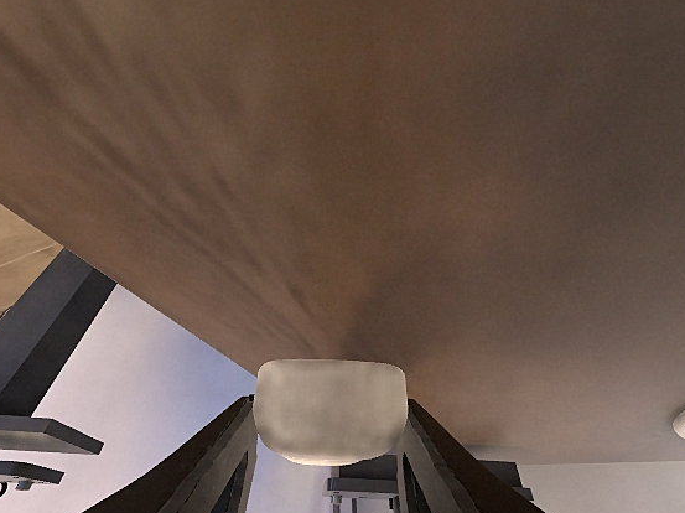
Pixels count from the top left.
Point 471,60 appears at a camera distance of 66 mm.
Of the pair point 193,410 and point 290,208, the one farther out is point 193,410.
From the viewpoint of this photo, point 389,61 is 67 mm away.
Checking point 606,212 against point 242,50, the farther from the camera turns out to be point 606,212.
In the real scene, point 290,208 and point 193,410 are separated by 785 mm, point to point.
